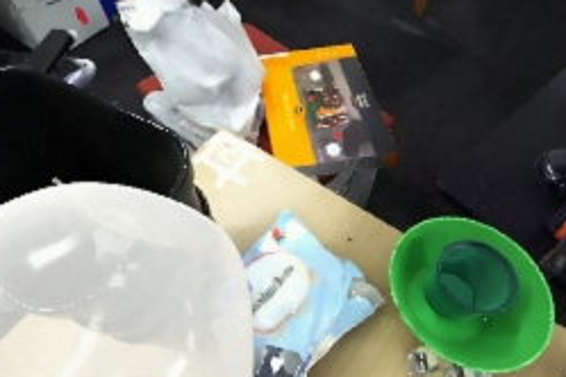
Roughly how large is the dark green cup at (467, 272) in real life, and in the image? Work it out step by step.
Real size ≈ 7.7 cm
Edges: (461, 240), (477, 317)
Apparent size = √((477 − 461)² + (317 − 240)²) = 79 px
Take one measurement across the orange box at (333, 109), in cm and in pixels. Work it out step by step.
Real size ≈ 25.3 cm
Edges: (266, 119), (377, 103)
Apparent size = √((377 − 266)² + (119 − 103)²) = 112 px
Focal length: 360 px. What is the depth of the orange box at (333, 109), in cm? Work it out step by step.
Depth = focal length × real size ÷ apparent size = 360 × 25.3 ÷ 112 = 81.3 cm
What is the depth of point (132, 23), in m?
0.675
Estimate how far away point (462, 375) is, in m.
0.372
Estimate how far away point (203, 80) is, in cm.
66.6
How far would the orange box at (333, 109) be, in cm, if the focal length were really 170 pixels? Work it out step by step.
Depth = focal length × real size ÷ apparent size = 170 × 25.3 ÷ 112 = 38.4 cm
